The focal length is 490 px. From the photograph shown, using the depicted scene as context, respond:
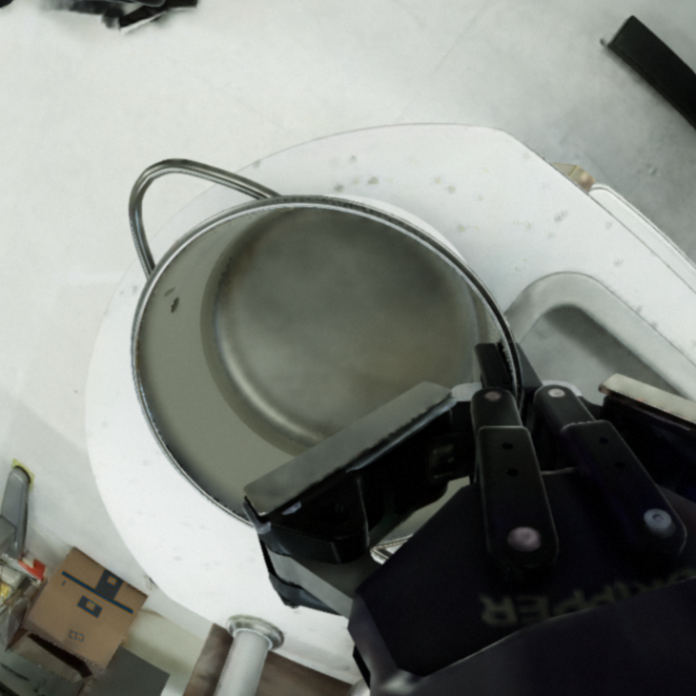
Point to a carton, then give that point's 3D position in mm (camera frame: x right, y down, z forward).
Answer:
(83, 592), at (-786, 715, 1157)

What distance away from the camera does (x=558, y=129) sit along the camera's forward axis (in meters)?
0.645

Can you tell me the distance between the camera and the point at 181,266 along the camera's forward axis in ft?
0.496

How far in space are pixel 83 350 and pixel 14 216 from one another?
33.5 cm

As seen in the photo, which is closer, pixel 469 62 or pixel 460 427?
pixel 460 427

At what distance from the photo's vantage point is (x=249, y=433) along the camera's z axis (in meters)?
0.212

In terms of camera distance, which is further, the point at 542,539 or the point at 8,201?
the point at 8,201

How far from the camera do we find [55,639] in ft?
3.241

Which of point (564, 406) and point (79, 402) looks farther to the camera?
point (79, 402)

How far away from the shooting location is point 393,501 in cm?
11.4

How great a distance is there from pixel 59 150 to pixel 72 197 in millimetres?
102

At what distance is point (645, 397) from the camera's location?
0.107 meters

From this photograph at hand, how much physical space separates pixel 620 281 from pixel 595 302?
15 millimetres

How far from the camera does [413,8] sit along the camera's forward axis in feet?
1.997

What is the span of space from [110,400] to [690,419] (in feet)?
0.904

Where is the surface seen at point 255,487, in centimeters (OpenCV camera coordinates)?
(-1.8, 2.7, 9.2)

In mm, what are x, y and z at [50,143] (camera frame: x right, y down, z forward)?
(-604, -395, 784)

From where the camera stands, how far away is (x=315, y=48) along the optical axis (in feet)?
2.157
